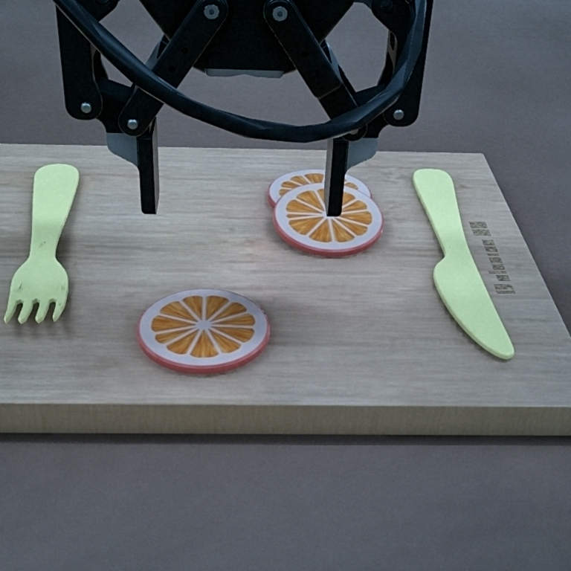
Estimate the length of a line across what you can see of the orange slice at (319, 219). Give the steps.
Physical size ≈ 5.8 cm
Edges: (273, 219), (383, 219)
Size in pixels = 383 − 273 = 110 px
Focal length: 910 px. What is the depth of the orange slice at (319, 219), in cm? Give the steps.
Distance = focal length × physical size ÷ size in pixels = 910 × 5.8 ÷ 110 = 48.0 cm
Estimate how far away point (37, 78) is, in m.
0.687
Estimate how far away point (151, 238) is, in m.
0.468
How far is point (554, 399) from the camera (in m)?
0.374
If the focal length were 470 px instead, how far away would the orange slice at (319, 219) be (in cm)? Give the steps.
Distance = focal length × physical size ÷ size in pixels = 470 × 5.8 ÷ 110 = 24.8 cm
